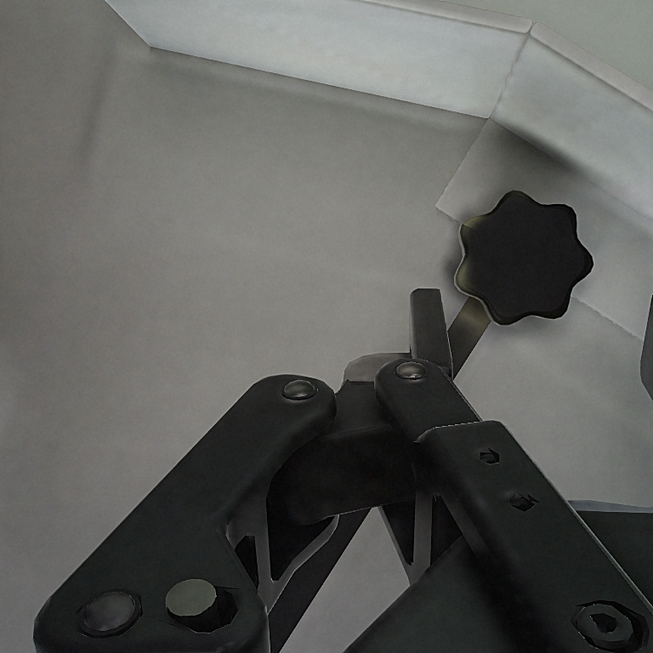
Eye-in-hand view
Could you tell me how far to the left or right pixel (171,48) is from the fingers?
Probably 4 inches left.

Tell me whether pixel (171,48) is above or below the gripper axis in the wrist view, and how far.
2 inches up.

Going 1.2 inches along the direction the fingers point: short of pixel (522,264) still? (Y/N)
N

do i go right to grab pixel (468,93)? (Y/N)
N

How far ahead of the fingertips is pixel (171,48), measured along the gripper's pointing direction?
I'd say 2 inches.

